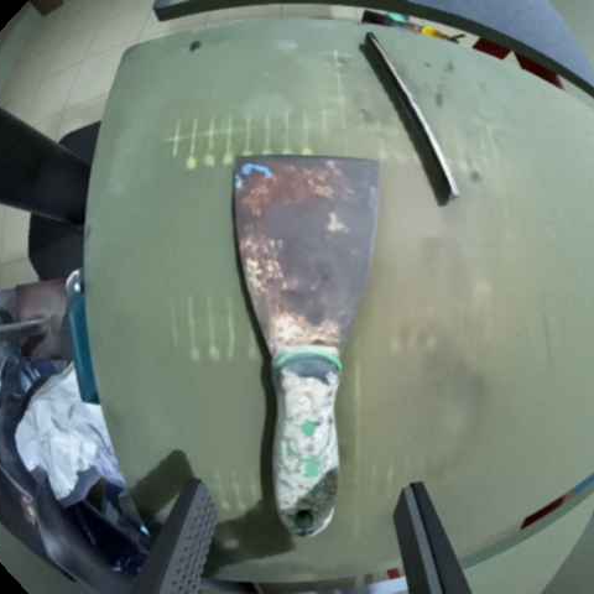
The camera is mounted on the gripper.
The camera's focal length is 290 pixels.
* **the thin metal strip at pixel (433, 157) observed depth:** 5.1 inches
* **lateral correction for the thin metal strip:** right
* **Aim at the rusty scraper image vertical direction:** up
